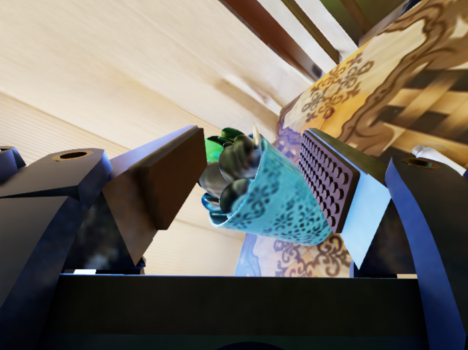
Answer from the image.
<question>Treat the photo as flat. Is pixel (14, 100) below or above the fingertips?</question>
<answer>above</answer>
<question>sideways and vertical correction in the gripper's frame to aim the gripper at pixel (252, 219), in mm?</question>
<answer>left: 2 mm and down: 82 mm</answer>
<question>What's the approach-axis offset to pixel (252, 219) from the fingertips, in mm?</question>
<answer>42 mm</answer>
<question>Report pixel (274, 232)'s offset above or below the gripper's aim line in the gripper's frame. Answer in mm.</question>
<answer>down: 110 mm</answer>
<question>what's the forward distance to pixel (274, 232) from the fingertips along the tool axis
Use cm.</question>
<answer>5.5 cm</answer>
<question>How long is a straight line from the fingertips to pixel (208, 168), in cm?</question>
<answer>8.6 cm</answer>
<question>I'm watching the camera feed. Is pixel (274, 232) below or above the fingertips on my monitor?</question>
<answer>below</answer>
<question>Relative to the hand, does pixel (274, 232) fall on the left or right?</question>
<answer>right</answer>
